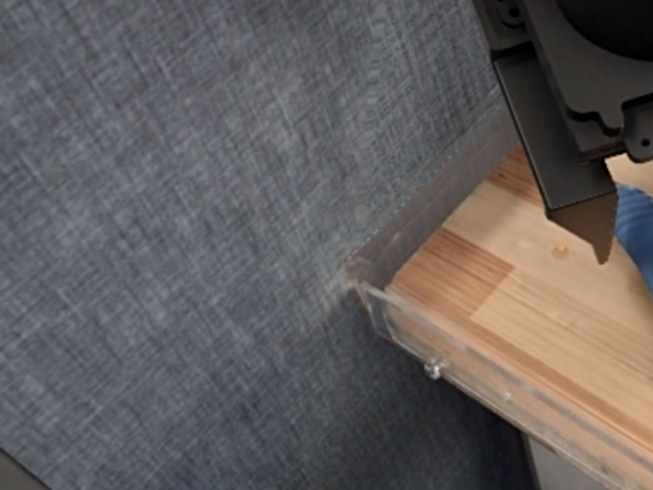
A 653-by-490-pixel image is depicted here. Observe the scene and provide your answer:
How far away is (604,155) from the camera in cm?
22.8

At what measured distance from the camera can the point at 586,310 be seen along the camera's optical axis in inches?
13.04

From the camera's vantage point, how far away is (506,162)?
0.390 m

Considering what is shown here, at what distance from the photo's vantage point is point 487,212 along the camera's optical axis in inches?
14.78

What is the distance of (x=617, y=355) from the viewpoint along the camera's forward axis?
316 millimetres

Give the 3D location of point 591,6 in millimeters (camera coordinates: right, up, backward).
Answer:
(69, 62, -211)

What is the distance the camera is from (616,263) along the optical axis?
340mm

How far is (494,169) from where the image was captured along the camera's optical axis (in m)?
0.390

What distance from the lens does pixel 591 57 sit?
0.225 meters

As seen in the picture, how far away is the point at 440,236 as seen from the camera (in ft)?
1.229
